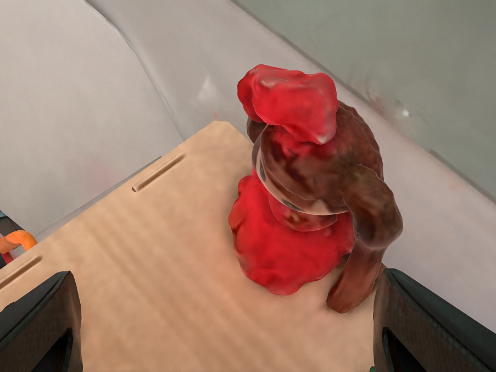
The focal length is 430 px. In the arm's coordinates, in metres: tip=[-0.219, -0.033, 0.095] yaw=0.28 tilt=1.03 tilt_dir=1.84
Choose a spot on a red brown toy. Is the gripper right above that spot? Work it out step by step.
Red brown toy: at (321, 143)
Where the gripper would land: (218, 357)
Gap right in the image ≈ 0.035 m
Gap up in the image ≈ 0.059 m
Image right, in the arm's axes = (cos(yaw), sin(yaw)) = (cos(0.28), sin(0.28)) = (0.961, 0.276)
Image up, in the arm's axes = (-sin(yaw), cos(yaw)) = (-0.276, 0.961)
Move = gap right × image right + gap up × image up = 0.035 × (0.961, 0.276) + 0.059 × (-0.276, 0.961) = (0.017, 0.066) m
Goal = tip + move = (-0.219, -0.033) + (0.017, 0.066) = (-0.202, 0.033) m
Length of the move = √(0.017² + 0.066²) = 0.068 m
Lined up (within 0.02 m)? 0.068 ≥ 0.02, so no
